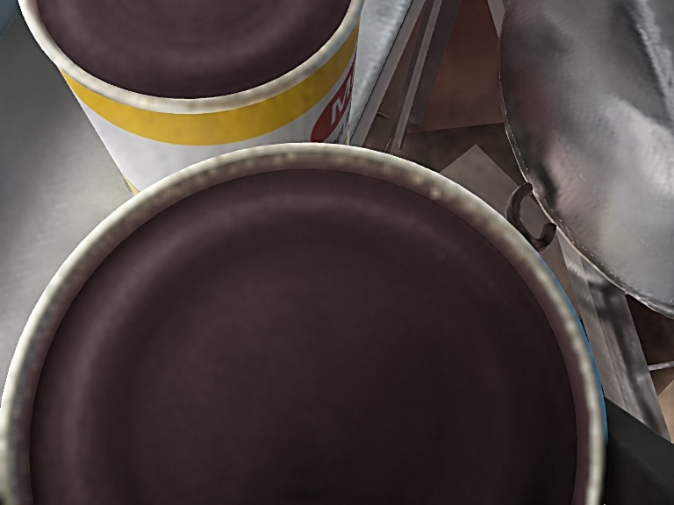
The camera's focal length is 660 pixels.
Between the point at (x=602, y=110) and the point at (x=533, y=252), the nearer to the camera turns out to be the point at (x=533, y=252).
Between the steel pot at pixel (x=545, y=243) and the point at (x=563, y=393), the nearer to the camera turns out to be the point at (x=563, y=393).
The direct distance between the point at (x=197, y=484) and the steel pot at pixel (x=545, y=243) works out to 0.338 meters.
The camera sees the point at (x=164, y=344) at a depth of 0.086 meters.
The camera depth at the point at (x=391, y=487) is 0.080 meters.
The range from the camera to the point at (x=197, y=484) is 0.080 meters.
The distance between the lens and the point at (x=245, y=450) is 0.081 meters.
